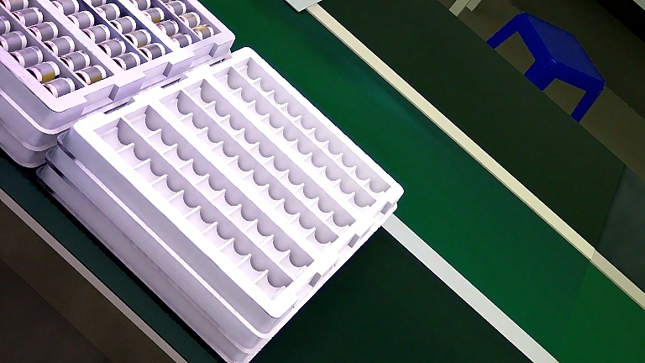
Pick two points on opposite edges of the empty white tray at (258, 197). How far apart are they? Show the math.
True size ≈ 26.7 cm
Edge pixels: (149, 89), (337, 269)
Apparent size = sqrt((337 - 149)^2 + (269 - 89)^2) = 260 px
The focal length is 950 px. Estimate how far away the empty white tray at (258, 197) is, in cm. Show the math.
Depth = focal length * true size / apparent size = 950 * 26.7 / 260 = 97.6 cm
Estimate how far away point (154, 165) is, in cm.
92.4
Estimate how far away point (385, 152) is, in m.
1.336
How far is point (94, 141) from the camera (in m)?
0.875
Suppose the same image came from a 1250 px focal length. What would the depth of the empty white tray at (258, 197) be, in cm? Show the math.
Depth = focal length * true size / apparent size = 1250 * 26.7 / 260 = 128.4 cm
